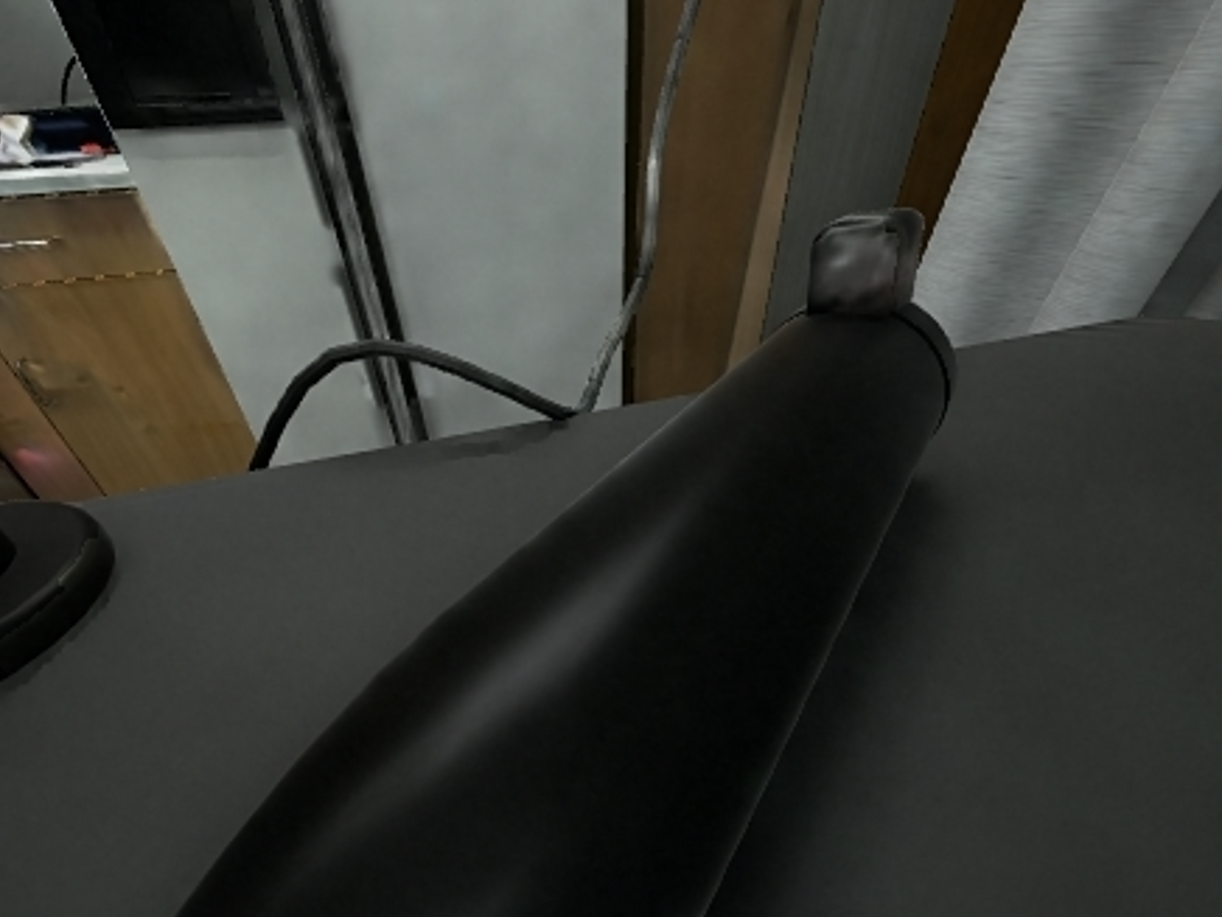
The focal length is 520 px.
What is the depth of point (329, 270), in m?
1.001
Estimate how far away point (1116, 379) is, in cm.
16.1
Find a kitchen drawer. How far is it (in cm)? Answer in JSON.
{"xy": [26, 256], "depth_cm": 100.5}
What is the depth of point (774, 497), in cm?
6.3
